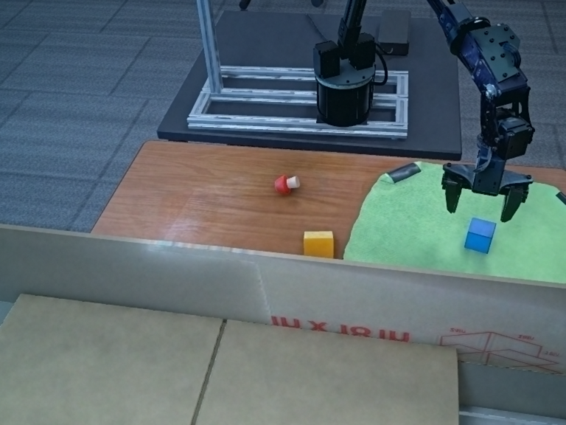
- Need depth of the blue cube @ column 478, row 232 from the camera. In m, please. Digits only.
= 0.733
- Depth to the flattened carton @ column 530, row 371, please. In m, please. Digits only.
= 0.636
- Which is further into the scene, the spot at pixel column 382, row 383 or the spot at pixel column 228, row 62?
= spot at pixel column 228, row 62
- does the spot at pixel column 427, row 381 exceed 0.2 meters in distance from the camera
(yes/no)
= yes
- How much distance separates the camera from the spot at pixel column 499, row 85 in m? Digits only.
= 0.591
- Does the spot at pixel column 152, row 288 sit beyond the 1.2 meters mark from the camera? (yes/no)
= no
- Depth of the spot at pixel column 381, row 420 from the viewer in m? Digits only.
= 0.570
